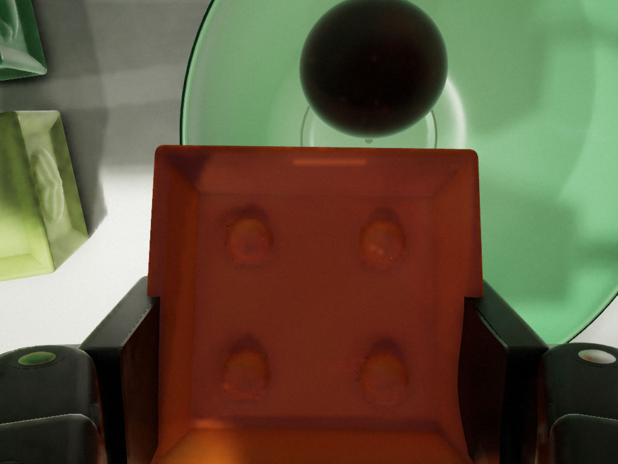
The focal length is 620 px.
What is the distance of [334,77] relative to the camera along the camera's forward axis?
20.7 cm

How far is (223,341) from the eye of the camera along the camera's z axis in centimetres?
10.1

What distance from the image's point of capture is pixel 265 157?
0.102m

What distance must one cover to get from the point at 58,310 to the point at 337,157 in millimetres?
198

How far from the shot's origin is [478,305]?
95mm

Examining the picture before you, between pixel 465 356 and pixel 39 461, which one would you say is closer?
pixel 39 461

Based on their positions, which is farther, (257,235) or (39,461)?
(257,235)

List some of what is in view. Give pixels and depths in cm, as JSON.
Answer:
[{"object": "toy plum", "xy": [363, 64], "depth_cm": 20.2}]

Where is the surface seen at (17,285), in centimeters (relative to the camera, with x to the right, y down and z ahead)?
(-12.0, 2.2, 25.6)

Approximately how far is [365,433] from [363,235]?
3.2cm

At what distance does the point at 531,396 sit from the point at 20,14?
0.228 meters

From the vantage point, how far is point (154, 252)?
0.100m

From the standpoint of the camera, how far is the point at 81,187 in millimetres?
252

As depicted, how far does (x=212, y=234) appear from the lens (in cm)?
10.4

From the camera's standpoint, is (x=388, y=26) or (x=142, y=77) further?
(x=142, y=77)

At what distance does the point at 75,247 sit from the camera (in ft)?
0.767

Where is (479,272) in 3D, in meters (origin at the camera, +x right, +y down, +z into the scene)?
(0.027, 0.007, 0.100)

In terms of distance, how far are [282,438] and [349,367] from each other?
0.050 ft
